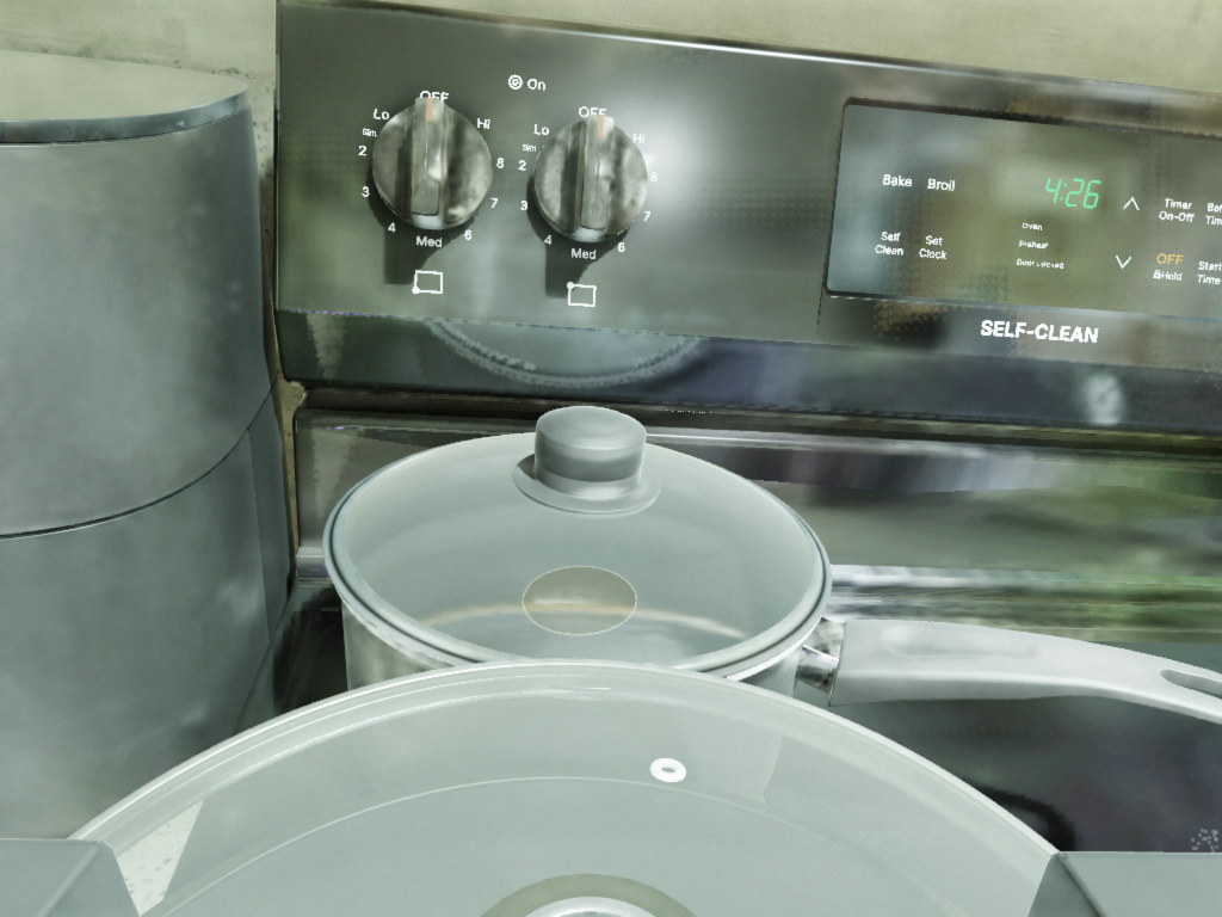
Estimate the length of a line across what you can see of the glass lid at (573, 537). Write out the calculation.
Real size ~ 19.2 cm
Endpoints: (324, 527), (824, 549)
Apparent size = sqrt((824 - 324)**2 + (549 - 527)**2) = 500 px
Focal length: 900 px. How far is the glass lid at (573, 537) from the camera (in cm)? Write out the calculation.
Distance = focal length * real size / apparent size = 900 * 19.2 / 500 = 34.6 cm
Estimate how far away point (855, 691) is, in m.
0.319
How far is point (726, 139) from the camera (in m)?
0.427
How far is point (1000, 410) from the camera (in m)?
0.484
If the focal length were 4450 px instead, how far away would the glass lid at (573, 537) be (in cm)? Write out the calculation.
Distance = focal length * real size / apparent size = 4450 * 19.2 / 500 = 170.9 cm
